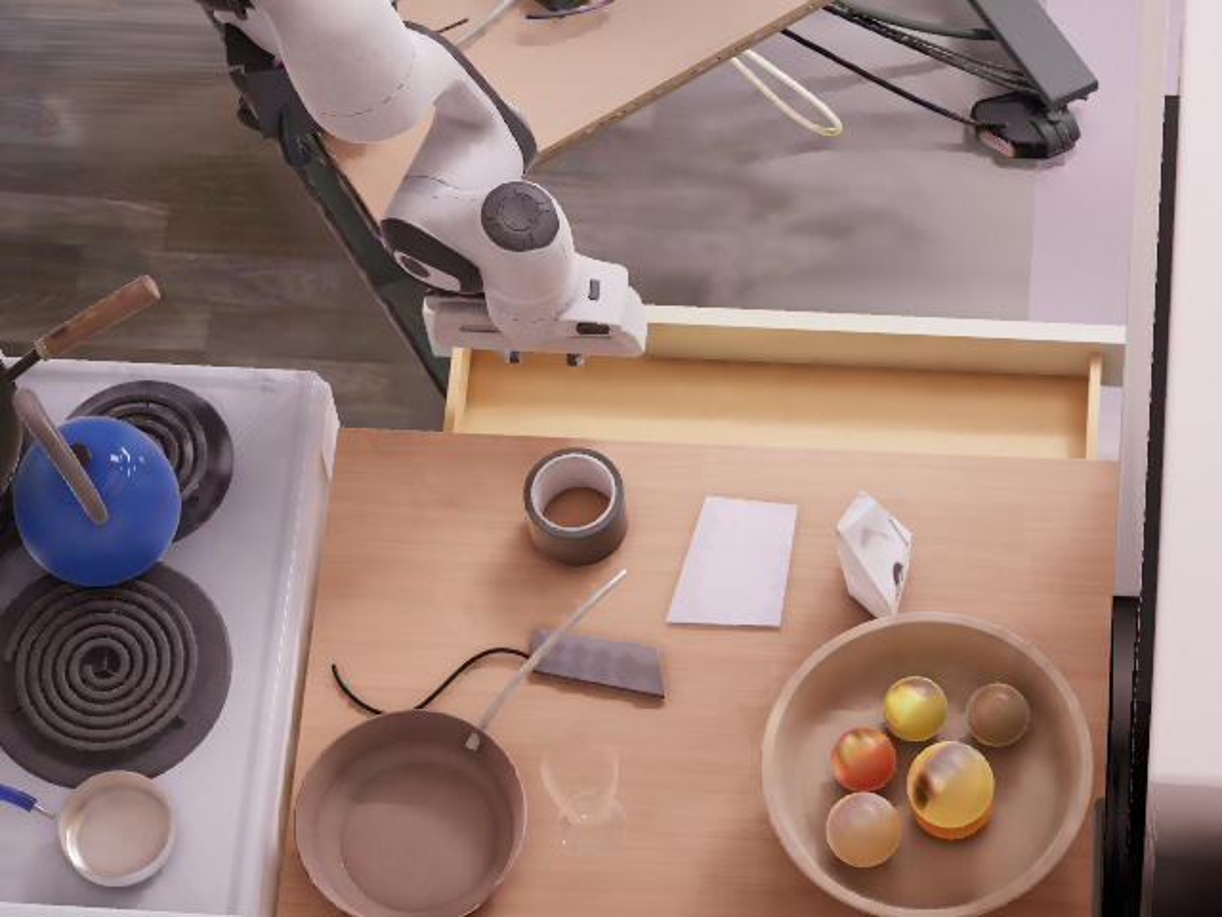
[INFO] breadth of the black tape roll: 0.09 metres
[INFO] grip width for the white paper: 0.10 metres
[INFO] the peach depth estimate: 4.24 metres
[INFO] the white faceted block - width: 0.07 metres
